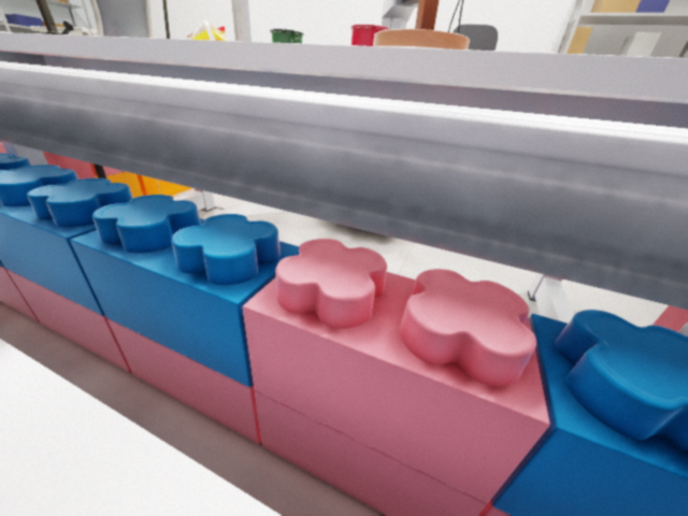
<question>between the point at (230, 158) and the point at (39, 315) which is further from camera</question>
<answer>the point at (39, 315)</answer>
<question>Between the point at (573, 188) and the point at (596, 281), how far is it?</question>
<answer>0.043 m</answer>
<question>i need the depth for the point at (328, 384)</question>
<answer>0.316 m</answer>
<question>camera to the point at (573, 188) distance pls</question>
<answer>0.109 m</answer>
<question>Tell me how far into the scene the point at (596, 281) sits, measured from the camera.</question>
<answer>0.122 m</answer>
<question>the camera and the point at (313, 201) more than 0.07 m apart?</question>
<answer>yes</answer>
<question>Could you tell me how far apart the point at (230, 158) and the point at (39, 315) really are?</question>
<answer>0.783 m</answer>
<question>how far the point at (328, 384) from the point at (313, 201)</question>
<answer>0.232 m</answer>
